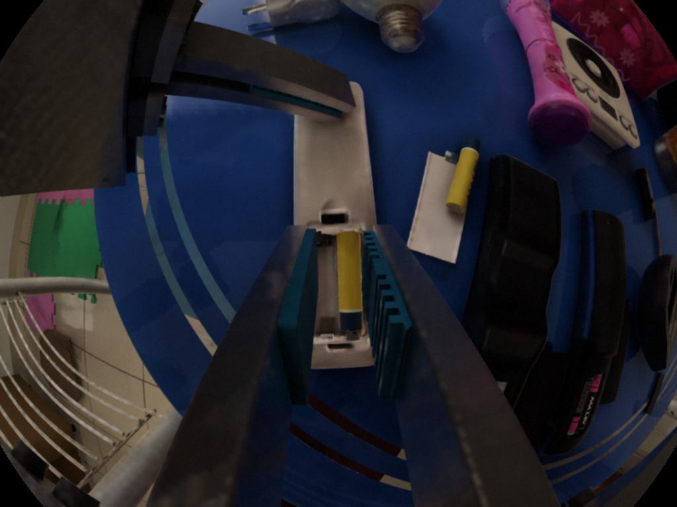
### Relative move from jaws to the pink toy microphone seen at (557,122)?
A) right by 12.8 cm, then up by 6.4 cm, then forward by 5.0 cm
B) right by 12.8 cm, then down by 6.4 cm, then forward by 5.0 cm
C) left by 12.8 cm, then up by 6.4 cm, then forward by 5.0 cm
D) left by 12.8 cm, then down by 6.4 cm, then forward by 5.0 cm
A

### Find the left/right offset of the white battery cover seen at (432,232) relative to the tips of the gripper.
A) left by 4.7 cm
B) right by 4.7 cm
B

### I need the distance between the fingertips and the yellow battery seen at (473,146).
A) 30.0 cm
B) 52.1 cm
C) 9.9 cm
D) 17.3 cm
C

### Determine if the spot at pixel (529,218) is positioned left of the end effector.
A) Yes
B) No
B

### Which way to the spot at pixel (565,133) from the tool tip, left or right?
A) left
B) right
B

### What's the spacing between the jaw tips and the spot at pixel (443,249)?
A) 9.6 cm
B) 19.8 cm
C) 6.7 cm
D) 13.8 cm
C

